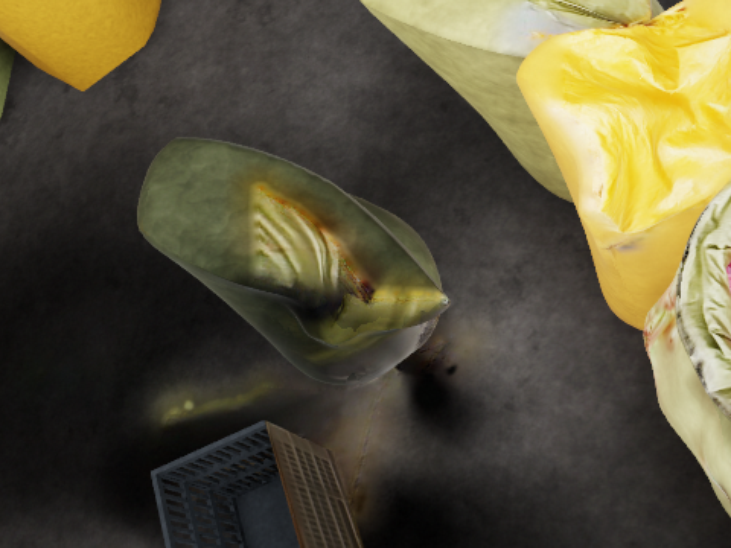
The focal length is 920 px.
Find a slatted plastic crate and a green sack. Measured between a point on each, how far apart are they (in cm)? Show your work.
Slatted plastic crate: at (300, 503), depth ≈ 165.5 cm
Green sack: at (698, 308), depth ≈ 111.6 cm
Gap across the image ≈ 63.4 cm
Depth gap = 165.5 - 111.6 = 53.9 cm
Straight-line distance = √(gap across the image² + depth gap²) = √(63.4² + 53.9²) = 83.2 cm
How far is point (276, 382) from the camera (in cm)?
208.4
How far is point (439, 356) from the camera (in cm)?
195.9
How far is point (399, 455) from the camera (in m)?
1.914
